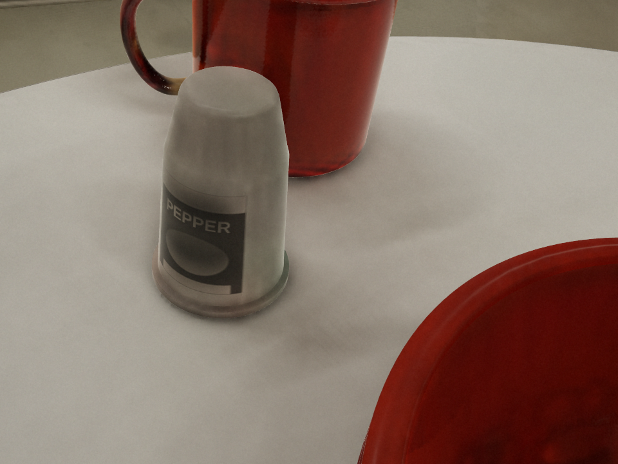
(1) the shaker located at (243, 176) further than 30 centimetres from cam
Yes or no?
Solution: no
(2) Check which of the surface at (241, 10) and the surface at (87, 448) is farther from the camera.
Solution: surface at (241, 10)
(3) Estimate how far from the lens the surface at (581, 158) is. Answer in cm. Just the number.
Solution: 31.2
